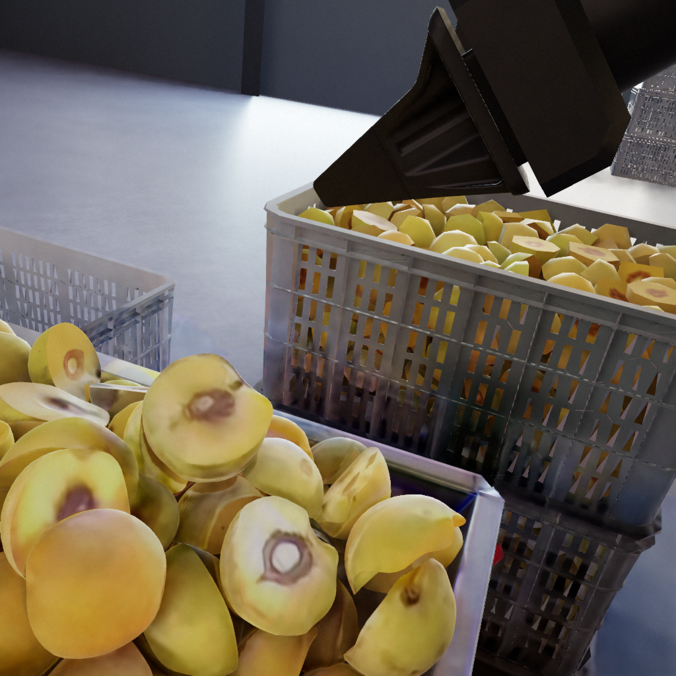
The point at (188, 663) appears at a camera distance of 28.7 centimetres.
The distance from the camera to the point at (490, 189) is 20.1 centimetres.
From the lens, the point at (25, 540) is about 26.4 centimetres away.
As far as I can tell, the point at (656, 249) is 81.8 centimetres from the camera.
In this image, the depth of the point at (333, 560) is roughly 33.5 centimetres.
Taking depth into account, the point at (25, 540) and the point at (645, 8) are 30.7 centimetres apart.
Of the point at (645, 8) and the point at (97, 441), the one nearer the lens is the point at (645, 8).
The distance separating the point at (490, 189) and the point at (188, 663) is roughly 24.5 centimetres.
